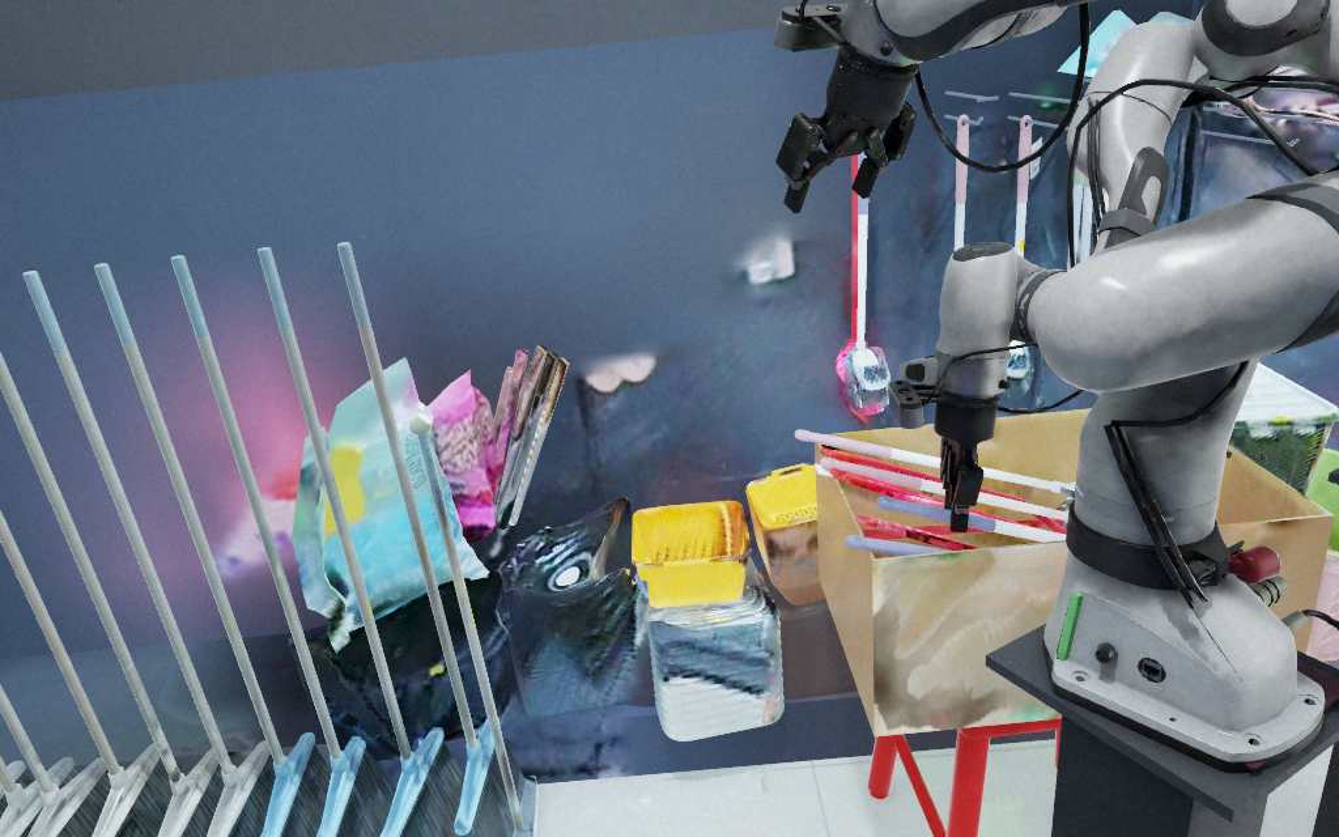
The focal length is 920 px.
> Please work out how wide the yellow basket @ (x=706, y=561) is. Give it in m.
~0.22 m
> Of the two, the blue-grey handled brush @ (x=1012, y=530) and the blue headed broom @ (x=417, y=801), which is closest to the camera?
The blue-grey handled brush
